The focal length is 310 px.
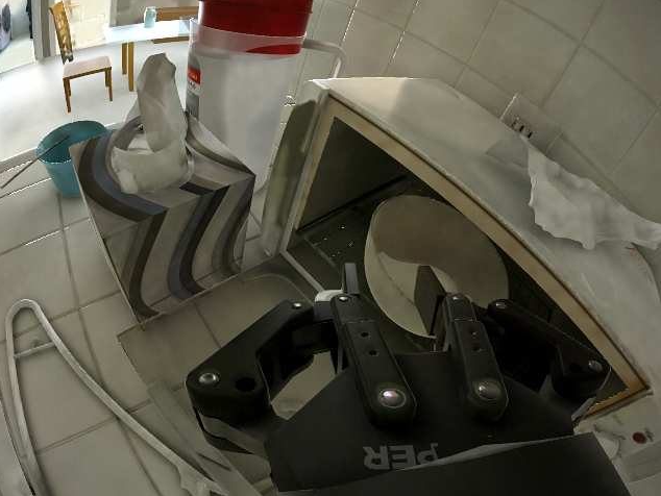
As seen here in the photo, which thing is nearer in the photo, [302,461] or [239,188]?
[302,461]

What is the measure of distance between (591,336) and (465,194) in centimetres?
11.1

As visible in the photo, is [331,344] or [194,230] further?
[194,230]

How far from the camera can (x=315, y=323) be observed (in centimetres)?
11.4

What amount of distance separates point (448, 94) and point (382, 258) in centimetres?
18.9

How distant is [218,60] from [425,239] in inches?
9.95

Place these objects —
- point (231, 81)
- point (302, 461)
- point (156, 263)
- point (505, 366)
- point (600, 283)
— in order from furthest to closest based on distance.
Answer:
point (231, 81) → point (156, 263) → point (600, 283) → point (505, 366) → point (302, 461)

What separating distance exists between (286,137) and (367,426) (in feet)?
0.669

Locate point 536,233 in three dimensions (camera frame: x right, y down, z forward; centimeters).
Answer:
(11.5, -0.8, 14.7)

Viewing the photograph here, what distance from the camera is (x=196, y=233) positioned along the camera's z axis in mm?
206

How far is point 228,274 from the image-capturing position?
285mm

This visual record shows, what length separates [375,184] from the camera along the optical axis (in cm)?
35.2

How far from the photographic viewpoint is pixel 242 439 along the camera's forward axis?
70 millimetres

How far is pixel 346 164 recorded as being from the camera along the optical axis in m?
0.262

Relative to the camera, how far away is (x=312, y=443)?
0.061 meters

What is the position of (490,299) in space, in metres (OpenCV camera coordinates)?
(0.130, 0.042, 0.229)

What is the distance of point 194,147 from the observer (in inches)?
8.31

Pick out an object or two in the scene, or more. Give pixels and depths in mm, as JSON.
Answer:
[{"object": "tissue", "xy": [132, 170], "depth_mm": 160}, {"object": "pitcher", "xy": [243, 101], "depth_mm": 269}, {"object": "plastic clothes hanger", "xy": [189, 472], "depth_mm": 173}, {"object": "white napkin", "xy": [562, 211], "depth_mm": 147}]
